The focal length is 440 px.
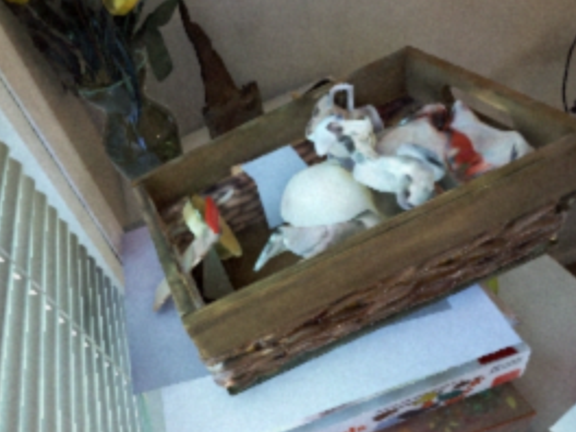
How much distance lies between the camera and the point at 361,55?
0.920 meters

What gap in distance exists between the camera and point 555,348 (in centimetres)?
49.6

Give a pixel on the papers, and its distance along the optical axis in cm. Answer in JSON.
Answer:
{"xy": [214, 411], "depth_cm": 35.5}

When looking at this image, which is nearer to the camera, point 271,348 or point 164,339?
point 271,348

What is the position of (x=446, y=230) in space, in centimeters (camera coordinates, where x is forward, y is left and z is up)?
(33.5, -9.7, -1.1)

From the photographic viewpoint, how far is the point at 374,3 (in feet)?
2.827

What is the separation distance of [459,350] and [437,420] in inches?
3.00

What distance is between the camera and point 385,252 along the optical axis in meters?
0.321

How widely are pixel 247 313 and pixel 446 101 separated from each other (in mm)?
280

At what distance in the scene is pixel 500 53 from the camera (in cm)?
106.8

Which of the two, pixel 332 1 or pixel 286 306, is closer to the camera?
pixel 286 306

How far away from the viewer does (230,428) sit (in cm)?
34.4

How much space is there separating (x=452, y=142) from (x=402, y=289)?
125 millimetres

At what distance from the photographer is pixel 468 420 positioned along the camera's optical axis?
1.322ft

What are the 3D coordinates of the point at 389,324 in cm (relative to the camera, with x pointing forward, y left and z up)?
(39.2, -7.4, -9.1)

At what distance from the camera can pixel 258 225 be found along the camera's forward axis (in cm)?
49.7

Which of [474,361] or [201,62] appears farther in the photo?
[201,62]

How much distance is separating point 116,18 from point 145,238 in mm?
346
